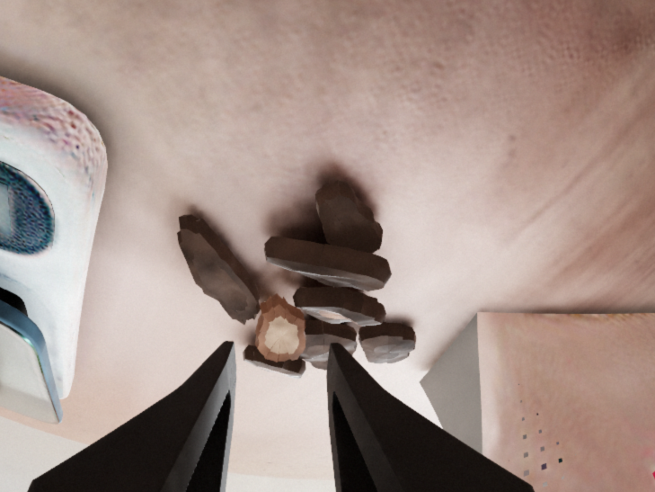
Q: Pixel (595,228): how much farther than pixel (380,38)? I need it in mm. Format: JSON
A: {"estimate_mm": 44}
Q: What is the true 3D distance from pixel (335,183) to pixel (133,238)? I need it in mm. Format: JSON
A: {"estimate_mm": 57}
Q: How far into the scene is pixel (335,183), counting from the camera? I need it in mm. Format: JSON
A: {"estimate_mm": 84}
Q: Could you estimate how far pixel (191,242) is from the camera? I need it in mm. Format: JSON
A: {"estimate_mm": 88}
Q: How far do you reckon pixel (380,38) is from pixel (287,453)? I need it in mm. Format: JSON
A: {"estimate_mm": 327}
